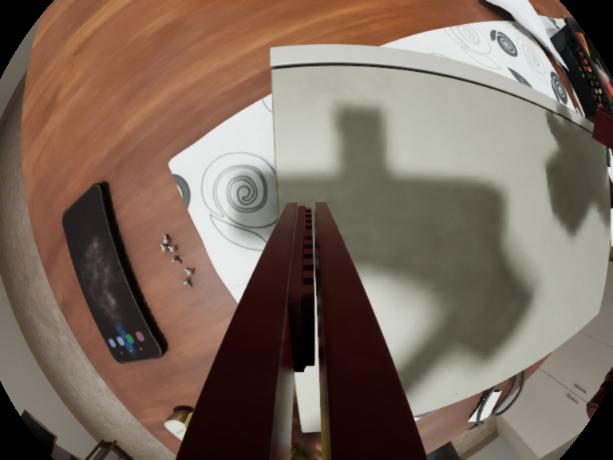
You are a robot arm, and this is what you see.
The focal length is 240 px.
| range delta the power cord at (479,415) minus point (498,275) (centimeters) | 4.5 |
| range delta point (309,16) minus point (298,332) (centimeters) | 11.6 |
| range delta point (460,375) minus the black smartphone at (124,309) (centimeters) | -3.3 |
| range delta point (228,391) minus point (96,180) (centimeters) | -14.3 |
